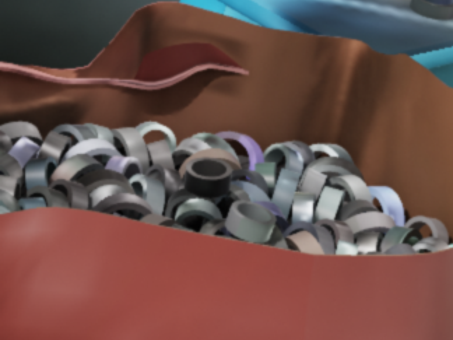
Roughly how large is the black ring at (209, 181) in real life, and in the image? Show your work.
True span: about 3.6 cm
Edge pixels: (184, 176), (231, 176)
Span in the image = 231 - 184 = 47 px
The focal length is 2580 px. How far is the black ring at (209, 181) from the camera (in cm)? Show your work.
Distance = focal length * true span / span in the image = 2580 * 3.6 / 47 = 197.6 cm
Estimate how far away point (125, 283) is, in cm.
152.6
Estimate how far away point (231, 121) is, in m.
2.094
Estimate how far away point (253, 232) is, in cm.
190.6
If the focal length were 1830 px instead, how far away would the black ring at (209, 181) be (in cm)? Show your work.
Distance = focal length * true span / span in the image = 1830 * 3.6 / 47 = 140.2 cm
